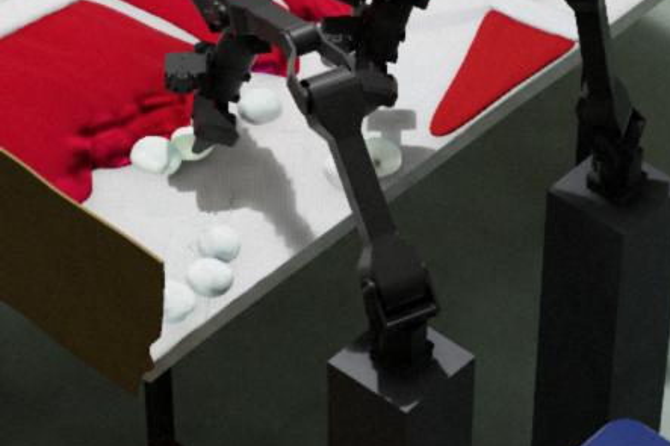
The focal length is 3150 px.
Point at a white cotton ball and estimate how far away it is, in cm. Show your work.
Pixel: (161, 148)
Endpoints: (130, 155), (181, 155)
Size in the image = 181 - 130 = 51 px
True size ≈ 7.2 cm
Distance = focal length * true size / size in the image = 3150 * 7.2 / 51 = 444.7 cm
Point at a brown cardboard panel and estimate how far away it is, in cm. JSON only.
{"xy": [43, 239], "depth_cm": 416.3}
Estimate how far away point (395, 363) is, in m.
4.170
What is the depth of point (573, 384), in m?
4.677
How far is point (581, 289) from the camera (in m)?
4.542
